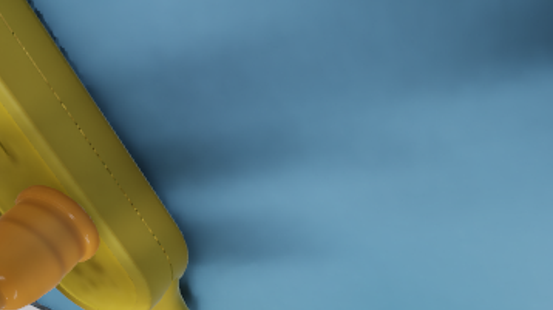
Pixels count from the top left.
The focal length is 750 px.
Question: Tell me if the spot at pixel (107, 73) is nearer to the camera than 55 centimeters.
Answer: yes

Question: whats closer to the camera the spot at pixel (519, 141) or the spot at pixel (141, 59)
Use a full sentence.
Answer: Of the two, the spot at pixel (519, 141) and the spot at pixel (141, 59), the one nearest the camera is the spot at pixel (519, 141).

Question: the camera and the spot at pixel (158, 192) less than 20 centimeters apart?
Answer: no

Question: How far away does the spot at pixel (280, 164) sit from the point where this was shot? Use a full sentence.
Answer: Looking through the camera, the spot at pixel (280, 164) is about 27.7 centimeters away.

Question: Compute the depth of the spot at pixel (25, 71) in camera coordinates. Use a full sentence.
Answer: Along the camera's viewing axis, the spot at pixel (25, 71) is 28.2 centimeters out.

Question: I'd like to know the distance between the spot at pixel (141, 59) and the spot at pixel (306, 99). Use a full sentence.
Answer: The segment joining the spot at pixel (141, 59) and the spot at pixel (306, 99) has a length of 6.4 centimeters.

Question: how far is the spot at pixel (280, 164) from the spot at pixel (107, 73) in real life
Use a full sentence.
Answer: The direct distance between the spot at pixel (107, 73) and the spot at pixel (280, 164) works out to 7.2 centimeters.

